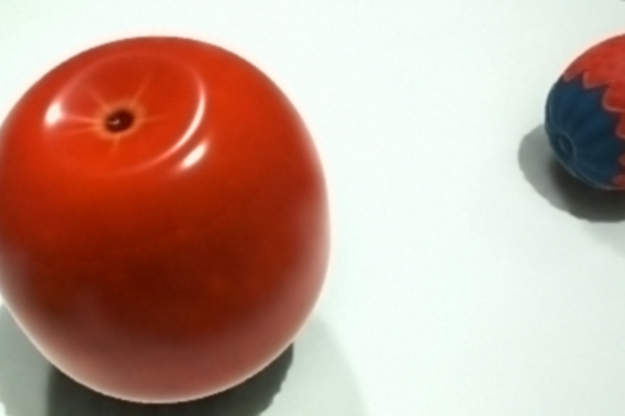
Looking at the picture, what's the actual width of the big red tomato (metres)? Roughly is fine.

0.07

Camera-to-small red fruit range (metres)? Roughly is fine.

0.19

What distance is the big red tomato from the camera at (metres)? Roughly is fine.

0.12

